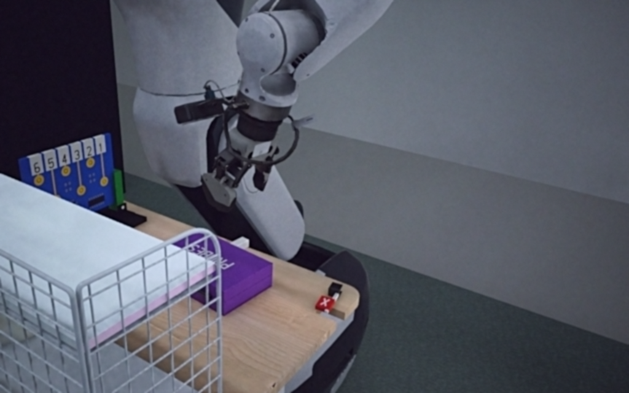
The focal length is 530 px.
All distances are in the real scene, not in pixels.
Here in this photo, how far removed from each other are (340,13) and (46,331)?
0.455 meters

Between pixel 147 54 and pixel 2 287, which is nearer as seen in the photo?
pixel 2 287

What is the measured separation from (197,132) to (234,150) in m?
0.298

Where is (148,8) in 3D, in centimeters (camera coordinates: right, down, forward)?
(-28.9, -32.7, 92.4)

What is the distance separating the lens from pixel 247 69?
0.659 metres

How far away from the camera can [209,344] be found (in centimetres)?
54.7

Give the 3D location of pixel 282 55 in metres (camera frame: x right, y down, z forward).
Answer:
(-0.038, -0.168, 0.630)

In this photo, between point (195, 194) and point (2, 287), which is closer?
point (2, 287)

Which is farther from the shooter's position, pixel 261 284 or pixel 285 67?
pixel 261 284

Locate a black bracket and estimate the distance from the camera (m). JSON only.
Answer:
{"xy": [333, 289], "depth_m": 0.835}

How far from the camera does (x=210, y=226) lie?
4.651 ft

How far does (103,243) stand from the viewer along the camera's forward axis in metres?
0.547

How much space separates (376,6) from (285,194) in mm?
712

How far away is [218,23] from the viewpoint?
0.952 meters

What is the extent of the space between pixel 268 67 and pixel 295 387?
0.828 metres

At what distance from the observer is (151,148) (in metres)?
1.072

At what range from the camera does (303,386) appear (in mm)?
1238

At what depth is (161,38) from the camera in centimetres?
94.6
